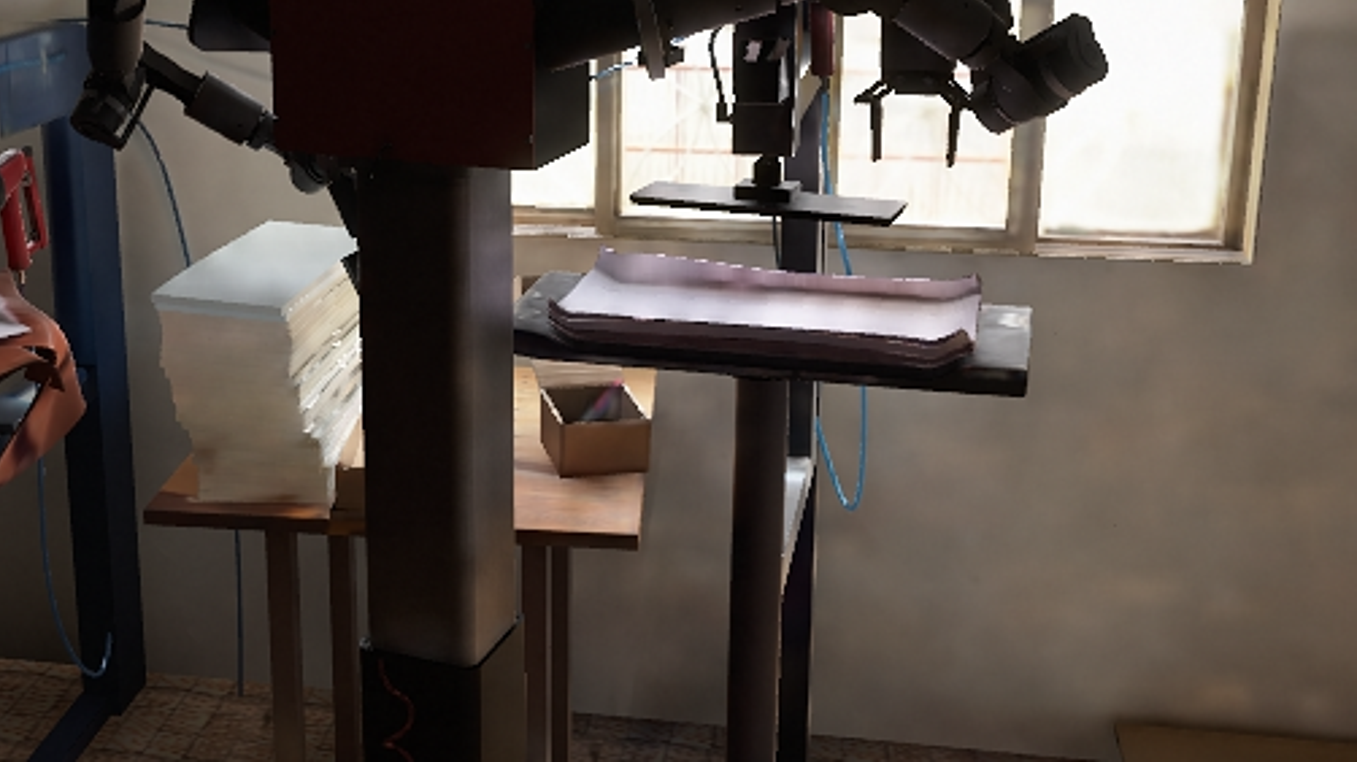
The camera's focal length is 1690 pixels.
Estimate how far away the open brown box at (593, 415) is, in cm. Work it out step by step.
Real size ~ 16.5 cm
Edges: (541, 420), (645, 412)
Size in the image = sqrt((645 - 541)**2 + (420 - 412)**2) = 104 px
Distance from the camera = focal length * real size / size in the image = 1690 * 16.5 / 104 = 268.1 cm
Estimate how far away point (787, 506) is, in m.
2.620
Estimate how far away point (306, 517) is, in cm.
243.2
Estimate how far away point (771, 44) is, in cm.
213.8
